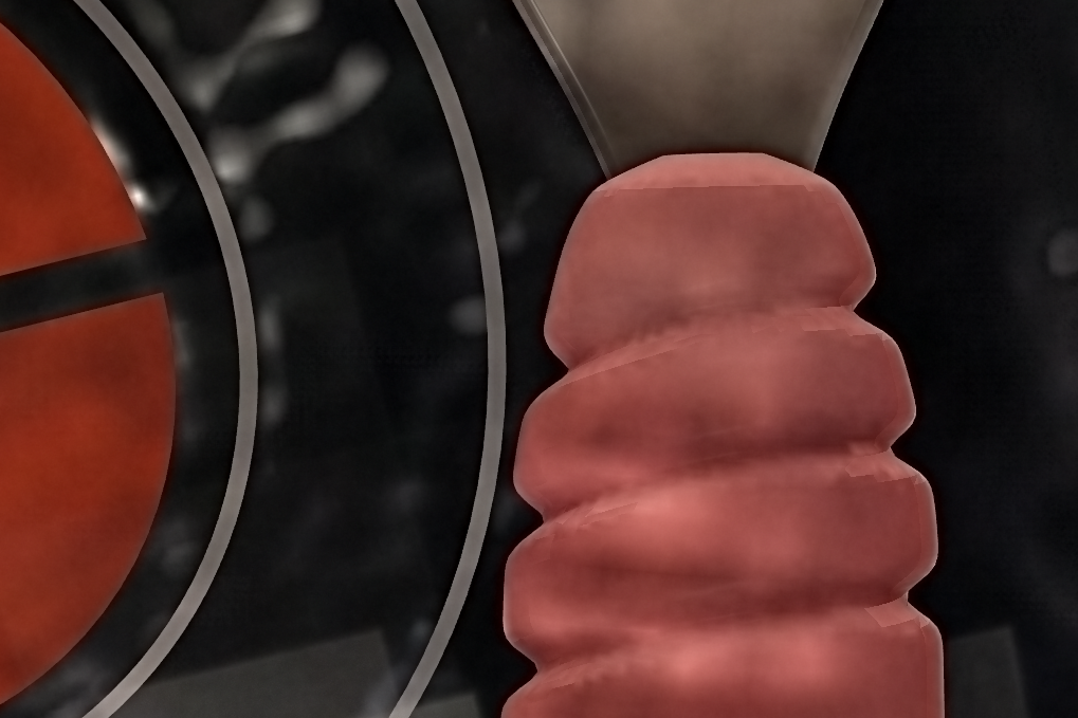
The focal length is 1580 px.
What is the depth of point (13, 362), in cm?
9.6
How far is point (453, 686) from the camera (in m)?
0.101
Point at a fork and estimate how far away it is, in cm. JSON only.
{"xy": [697, 530], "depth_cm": 6.0}
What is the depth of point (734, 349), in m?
0.060
